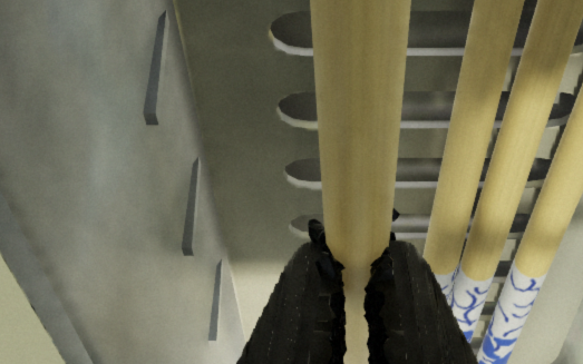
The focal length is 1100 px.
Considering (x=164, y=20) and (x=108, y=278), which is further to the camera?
(x=164, y=20)

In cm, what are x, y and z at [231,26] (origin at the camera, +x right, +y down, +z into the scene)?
(-0.9, -2.3, 16.4)

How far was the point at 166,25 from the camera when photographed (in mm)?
166

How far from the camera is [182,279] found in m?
0.19

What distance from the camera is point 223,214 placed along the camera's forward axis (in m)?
0.21

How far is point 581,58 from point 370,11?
12.2 cm

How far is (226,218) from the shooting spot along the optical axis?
0.21 metres

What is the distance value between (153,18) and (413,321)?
0.08 metres

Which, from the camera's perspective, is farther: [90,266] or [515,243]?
[515,243]

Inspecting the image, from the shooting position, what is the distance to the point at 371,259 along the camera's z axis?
109 mm

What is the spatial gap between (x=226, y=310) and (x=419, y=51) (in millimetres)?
102

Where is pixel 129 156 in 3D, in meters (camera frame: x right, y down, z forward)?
(-0.021, -0.003, 0.149)

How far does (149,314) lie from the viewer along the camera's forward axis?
0.17m

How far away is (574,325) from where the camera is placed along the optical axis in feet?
0.85

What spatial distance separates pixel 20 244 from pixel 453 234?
0.355 ft

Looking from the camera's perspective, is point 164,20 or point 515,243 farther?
point 515,243

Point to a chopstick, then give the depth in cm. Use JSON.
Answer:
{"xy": [526, 273], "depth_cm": 21.5}

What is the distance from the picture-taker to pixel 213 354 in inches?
9.16
